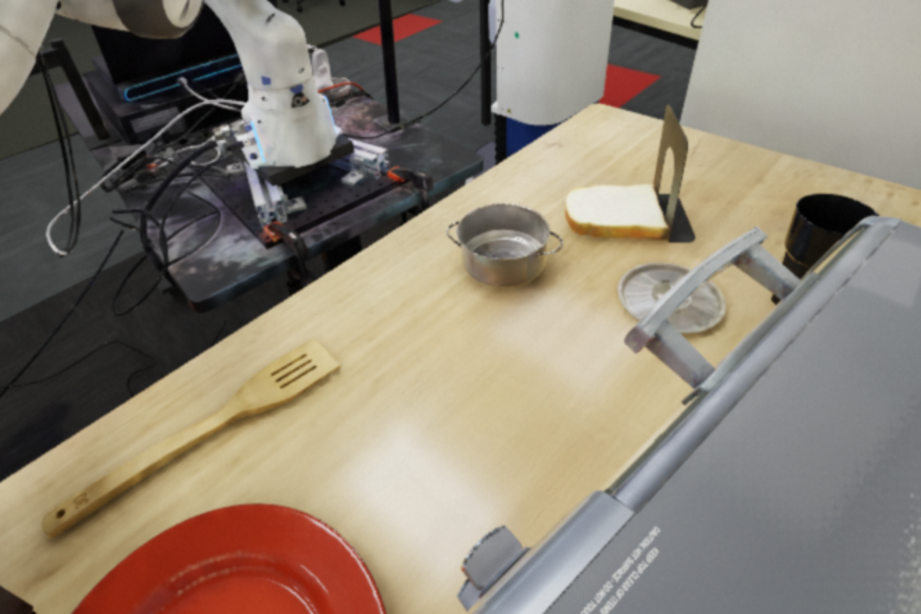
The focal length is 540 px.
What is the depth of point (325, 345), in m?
0.64
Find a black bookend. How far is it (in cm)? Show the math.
Location: (670, 205)
Opposite edges: (666, 107), (677, 242)
Apparent span = sqrt((677 - 666)^2 + (242 - 107)^2) = 135 px
Actual span: about 18.7 cm
Depth = focal length * actual span / apparent span = 540 * 18.7 / 135 = 74.8 cm
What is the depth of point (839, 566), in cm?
20.6
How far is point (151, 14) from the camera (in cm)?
48.7
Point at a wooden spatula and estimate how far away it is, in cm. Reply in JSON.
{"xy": [261, 395], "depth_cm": 57.9}
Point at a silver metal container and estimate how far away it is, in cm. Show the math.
Location: (518, 247)
Opposite edges: (464, 270), (543, 217)
Apparent span = sqrt((543 - 464)^2 + (270 - 217)^2) = 95 px
Actual span: about 12.6 cm
Depth = focal length * actual span / apparent span = 540 * 12.6 / 95 = 71.6 cm
